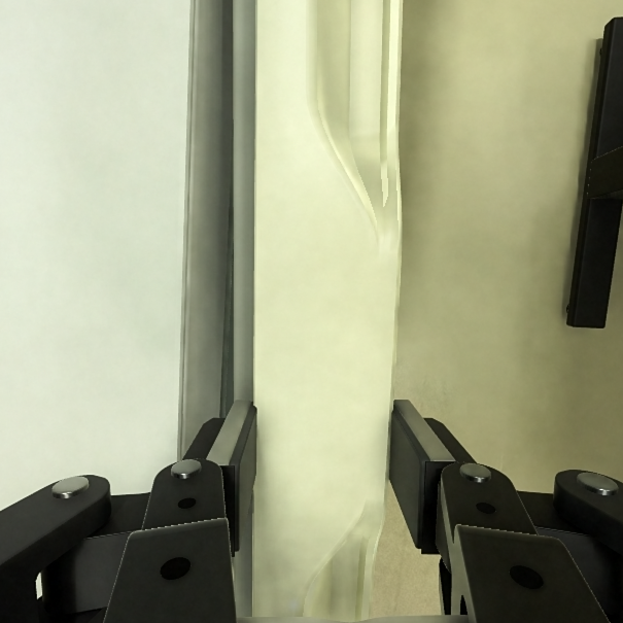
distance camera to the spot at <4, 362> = 11.7 cm.
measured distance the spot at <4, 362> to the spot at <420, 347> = 90.5 cm.
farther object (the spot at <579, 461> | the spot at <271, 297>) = The spot at <579, 461>.
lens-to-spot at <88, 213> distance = 10.9 cm.
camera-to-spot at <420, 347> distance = 94.3 cm.
